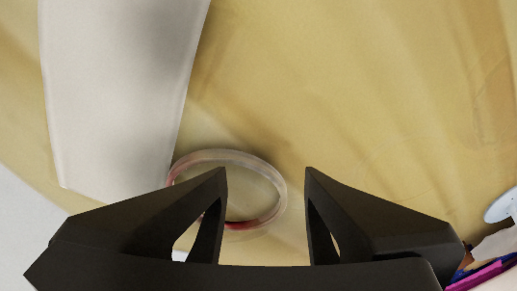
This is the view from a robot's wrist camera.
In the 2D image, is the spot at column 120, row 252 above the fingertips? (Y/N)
N.
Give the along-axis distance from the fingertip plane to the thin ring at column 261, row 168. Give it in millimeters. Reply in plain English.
Moving straight along its axis, the tool tip reaches the level of the thin ring at column 261, row 168 after 35 mm.
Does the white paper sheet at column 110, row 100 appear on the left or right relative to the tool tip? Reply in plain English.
To reach the white paper sheet at column 110, row 100, the hand has to go left.
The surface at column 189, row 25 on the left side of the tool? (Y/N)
Y
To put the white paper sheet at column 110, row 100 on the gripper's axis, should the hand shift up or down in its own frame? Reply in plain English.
For pointing at the white paper sheet at column 110, row 100, the required vertical shift in the gripper's frame is up.
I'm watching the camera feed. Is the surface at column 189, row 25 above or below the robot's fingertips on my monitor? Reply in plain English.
The surface at column 189, row 25 appears above the robot's fingertips in the photo.
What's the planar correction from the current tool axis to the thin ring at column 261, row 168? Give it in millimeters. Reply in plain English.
The alignment correction needed for the thin ring at column 261, row 168 in the tool frame is 4 mm to the left and 15 mm down.
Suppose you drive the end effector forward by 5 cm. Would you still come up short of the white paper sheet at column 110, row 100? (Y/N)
N
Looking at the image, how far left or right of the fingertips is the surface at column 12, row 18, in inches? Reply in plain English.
Lining my fingers up with the surface at column 12, row 18 takes a sideways move of 5.5 in to the left.
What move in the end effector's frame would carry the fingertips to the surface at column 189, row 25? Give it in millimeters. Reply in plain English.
The fingertips will meet the surface at column 189, row 25 after a gripper-frame move of 32 mm to the left, 64 mm up and 18 mm forward.
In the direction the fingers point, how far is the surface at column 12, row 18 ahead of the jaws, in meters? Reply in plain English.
The axial distance from the jaws to the surface at column 12, row 18 is 0.012 m.
